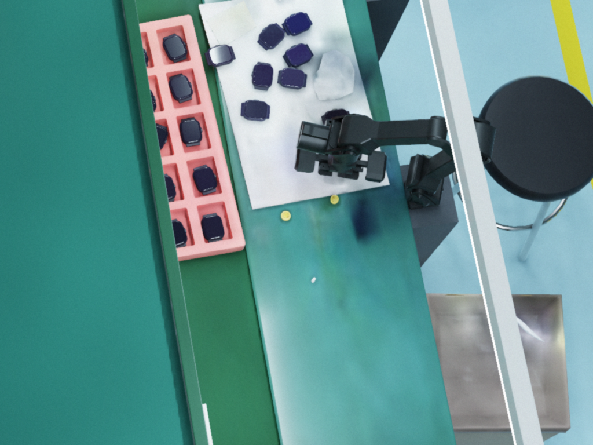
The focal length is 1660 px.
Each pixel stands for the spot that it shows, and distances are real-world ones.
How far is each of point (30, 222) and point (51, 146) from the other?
13.8cm

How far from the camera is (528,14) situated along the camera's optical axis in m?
4.507

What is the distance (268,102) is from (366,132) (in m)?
0.375

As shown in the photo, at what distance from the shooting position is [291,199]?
11.404 ft

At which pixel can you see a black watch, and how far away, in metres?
[186, 126], 3.478 metres

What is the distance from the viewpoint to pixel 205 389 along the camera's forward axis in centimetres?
335.9

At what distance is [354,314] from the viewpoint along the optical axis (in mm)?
3431

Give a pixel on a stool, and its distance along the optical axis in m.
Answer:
(528, 132), 3.903 m

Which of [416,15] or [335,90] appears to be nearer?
[335,90]

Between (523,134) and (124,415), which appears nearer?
(124,415)

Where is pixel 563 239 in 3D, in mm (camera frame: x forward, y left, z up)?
(4341, -699, -43)

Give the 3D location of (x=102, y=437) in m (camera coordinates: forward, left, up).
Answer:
(2.693, 0.314, -0.348)

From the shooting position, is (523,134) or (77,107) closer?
(77,107)

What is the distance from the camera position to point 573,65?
176.48 inches

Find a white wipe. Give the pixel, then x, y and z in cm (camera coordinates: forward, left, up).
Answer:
[340, 77], at (355.7, -9.5, 31.0)

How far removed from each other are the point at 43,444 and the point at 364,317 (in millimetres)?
948

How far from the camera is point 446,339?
12.752ft

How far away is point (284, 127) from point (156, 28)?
34.4 cm

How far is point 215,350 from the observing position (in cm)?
338.3

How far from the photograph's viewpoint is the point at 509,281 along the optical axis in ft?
14.070
